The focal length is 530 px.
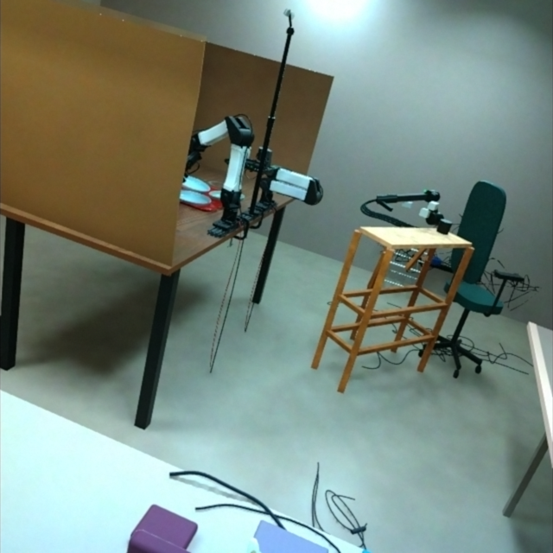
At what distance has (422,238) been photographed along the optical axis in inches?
106.76

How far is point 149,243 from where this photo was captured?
1828mm

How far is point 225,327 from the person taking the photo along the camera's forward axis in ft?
10.073

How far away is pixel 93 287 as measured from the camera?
3125 millimetres

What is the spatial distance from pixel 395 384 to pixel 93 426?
164.4 centimetres

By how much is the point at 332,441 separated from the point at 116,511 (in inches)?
61.03

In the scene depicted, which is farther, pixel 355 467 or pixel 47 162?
pixel 355 467

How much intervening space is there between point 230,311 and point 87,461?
7.395 ft

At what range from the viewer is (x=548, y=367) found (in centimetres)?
189.1

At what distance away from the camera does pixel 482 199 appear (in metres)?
2.993

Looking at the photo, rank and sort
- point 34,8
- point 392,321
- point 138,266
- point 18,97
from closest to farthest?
point 34,8 < point 18,97 < point 392,321 < point 138,266

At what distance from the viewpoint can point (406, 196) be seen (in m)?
2.992

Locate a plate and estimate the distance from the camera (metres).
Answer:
(187, 194), 2.673 metres

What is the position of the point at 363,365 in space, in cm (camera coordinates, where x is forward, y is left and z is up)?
(306.5, -50.4, -51.9)

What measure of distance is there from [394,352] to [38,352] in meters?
2.042

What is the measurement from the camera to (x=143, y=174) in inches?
69.21

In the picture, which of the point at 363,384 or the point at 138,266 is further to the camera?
the point at 138,266

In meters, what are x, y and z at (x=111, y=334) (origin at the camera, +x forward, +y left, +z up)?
(2.708, 0.848, -0.299)
